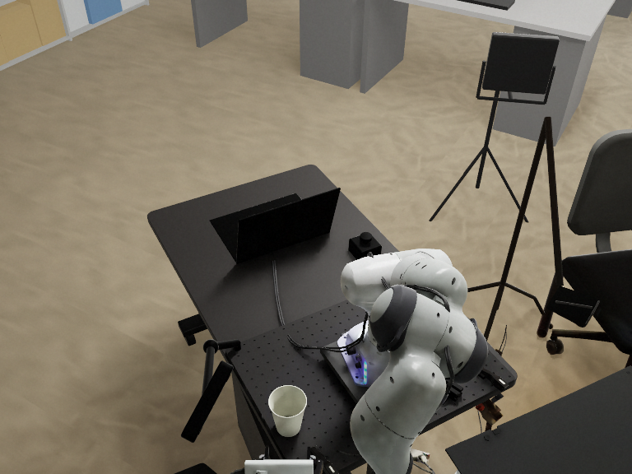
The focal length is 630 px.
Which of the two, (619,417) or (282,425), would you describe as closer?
(282,425)

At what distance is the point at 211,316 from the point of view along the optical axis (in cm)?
184.1

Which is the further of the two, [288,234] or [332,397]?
[288,234]

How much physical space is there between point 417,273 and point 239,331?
0.775 metres

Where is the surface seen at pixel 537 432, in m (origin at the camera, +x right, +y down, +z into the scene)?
(0.552, 0.486, 1.578)

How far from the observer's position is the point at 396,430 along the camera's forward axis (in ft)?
3.316

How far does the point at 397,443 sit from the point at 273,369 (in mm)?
710

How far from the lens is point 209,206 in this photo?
2231 millimetres

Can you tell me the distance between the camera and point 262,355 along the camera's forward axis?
1.722 metres

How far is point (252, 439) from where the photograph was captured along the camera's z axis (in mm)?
2159

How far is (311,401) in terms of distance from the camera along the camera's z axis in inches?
63.51

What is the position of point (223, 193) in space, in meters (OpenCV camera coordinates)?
(-0.334, -0.156, 2.291)

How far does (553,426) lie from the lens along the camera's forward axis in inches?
62.64

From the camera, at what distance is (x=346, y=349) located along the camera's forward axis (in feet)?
5.290

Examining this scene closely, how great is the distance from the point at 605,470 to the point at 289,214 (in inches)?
42.27

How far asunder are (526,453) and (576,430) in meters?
0.156

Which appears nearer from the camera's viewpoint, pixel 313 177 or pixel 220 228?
pixel 220 228

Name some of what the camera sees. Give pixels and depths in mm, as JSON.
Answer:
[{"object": "laptop", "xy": [273, 231], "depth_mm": 1962}, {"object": "paper cup", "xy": [287, 422], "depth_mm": 1477}]
